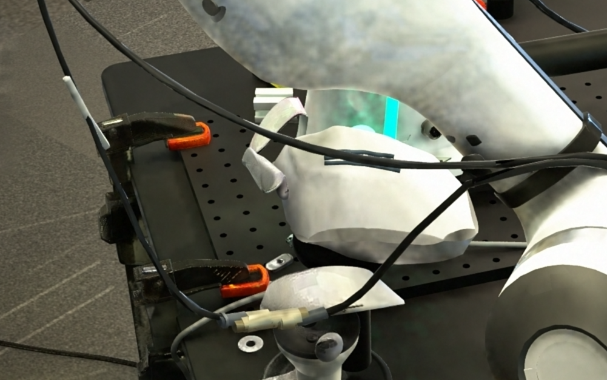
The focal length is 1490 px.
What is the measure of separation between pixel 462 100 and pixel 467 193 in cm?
25.0

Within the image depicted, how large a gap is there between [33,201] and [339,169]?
1716mm

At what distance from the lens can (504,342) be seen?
2.328 feet

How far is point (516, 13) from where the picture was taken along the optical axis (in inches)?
61.35

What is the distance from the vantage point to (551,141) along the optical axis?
2.599 ft

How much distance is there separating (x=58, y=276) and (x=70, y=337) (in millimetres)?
161

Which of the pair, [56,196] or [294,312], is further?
[56,196]

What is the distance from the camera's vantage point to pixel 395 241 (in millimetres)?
1029

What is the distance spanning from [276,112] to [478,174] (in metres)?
0.343

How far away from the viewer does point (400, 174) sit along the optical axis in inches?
39.22

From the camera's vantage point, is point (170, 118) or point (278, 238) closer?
point (278, 238)

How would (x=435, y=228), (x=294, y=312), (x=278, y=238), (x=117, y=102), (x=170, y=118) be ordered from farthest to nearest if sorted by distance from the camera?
(x=117, y=102), (x=170, y=118), (x=278, y=238), (x=435, y=228), (x=294, y=312)

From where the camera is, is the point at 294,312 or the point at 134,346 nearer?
the point at 294,312

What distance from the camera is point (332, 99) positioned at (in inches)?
48.16

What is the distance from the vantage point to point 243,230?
4.093ft

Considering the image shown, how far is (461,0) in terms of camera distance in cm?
75.9

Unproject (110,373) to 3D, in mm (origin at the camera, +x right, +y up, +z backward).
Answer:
(-292, -276, -2248)

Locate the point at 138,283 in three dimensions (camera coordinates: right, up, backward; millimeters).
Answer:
(-159, -90, -1437)

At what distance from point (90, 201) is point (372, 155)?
5.474ft

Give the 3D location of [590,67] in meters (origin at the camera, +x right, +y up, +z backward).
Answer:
(0.247, 0.105, -1.287)

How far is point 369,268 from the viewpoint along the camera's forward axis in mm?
1019

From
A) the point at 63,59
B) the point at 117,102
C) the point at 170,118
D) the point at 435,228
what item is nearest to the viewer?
the point at 63,59

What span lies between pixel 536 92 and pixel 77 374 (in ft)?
5.150
